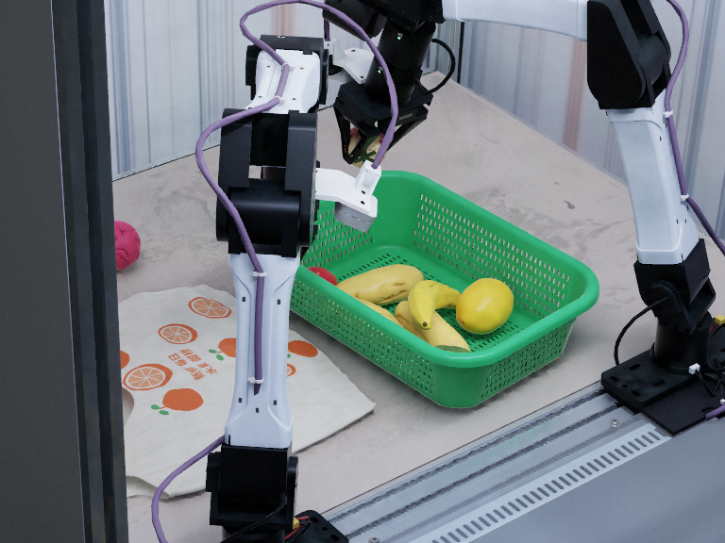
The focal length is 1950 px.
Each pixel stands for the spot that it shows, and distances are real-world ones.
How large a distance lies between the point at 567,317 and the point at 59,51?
1124mm

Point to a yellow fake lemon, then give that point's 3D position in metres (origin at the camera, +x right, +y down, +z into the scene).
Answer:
(492, 310), at (0.153, 0.046, 2.310)

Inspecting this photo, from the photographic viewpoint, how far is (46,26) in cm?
119.2

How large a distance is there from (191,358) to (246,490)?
0.374 metres

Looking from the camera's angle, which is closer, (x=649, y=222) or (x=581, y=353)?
(x=649, y=222)

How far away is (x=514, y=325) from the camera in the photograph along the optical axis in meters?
2.362

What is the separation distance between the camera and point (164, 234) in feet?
8.252

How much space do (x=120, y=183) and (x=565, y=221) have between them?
0.596m

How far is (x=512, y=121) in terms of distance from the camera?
2.796 m

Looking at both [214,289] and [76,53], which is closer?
[76,53]

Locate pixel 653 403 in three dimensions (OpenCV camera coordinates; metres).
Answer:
(0.333, 0.152, 2.233)

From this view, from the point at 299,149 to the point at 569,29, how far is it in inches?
16.89

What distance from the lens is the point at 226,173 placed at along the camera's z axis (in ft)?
5.988

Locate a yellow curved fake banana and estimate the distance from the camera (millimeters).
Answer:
(428, 301), 2260 millimeters

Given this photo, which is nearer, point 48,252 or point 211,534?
point 48,252

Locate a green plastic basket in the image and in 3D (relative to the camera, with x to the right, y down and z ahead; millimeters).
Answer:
(448,377), at (96, 118, 2179)

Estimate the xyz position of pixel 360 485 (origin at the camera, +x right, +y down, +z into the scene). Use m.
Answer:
(-0.003, 0.231, 2.111)

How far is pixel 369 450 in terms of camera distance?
2161 millimetres

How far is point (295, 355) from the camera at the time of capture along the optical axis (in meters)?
2.276

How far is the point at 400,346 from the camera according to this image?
221.3 cm
